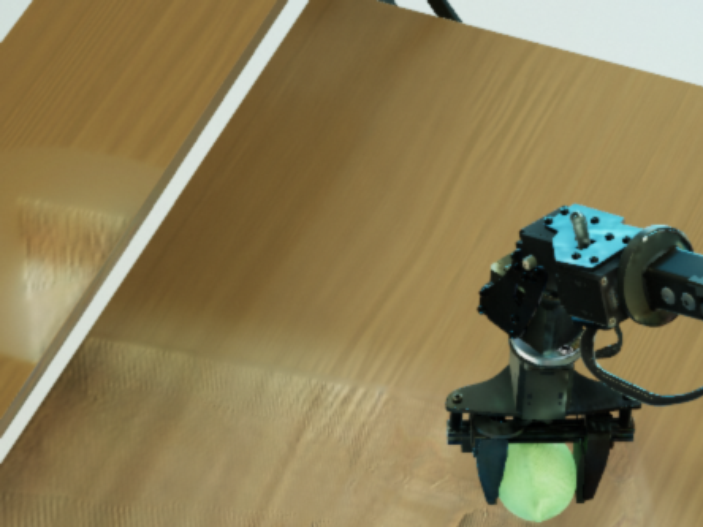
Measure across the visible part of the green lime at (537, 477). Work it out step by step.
Real size ~ 4.2 cm
Opposite edges: (537, 443), (537, 521)
Size in the image = 521 - 443 = 78 px
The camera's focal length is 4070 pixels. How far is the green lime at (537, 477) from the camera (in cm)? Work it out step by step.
Distance from the camera = focal length * real size / size in the image = 4070 * 4.2 / 78 = 219.2 cm
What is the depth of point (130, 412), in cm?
228.0
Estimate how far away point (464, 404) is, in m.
2.123
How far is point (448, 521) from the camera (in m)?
2.228
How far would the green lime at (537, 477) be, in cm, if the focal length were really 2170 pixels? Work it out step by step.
Distance from the camera = focal length * real size / size in the image = 2170 * 4.2 / 78 = 116.8 cm
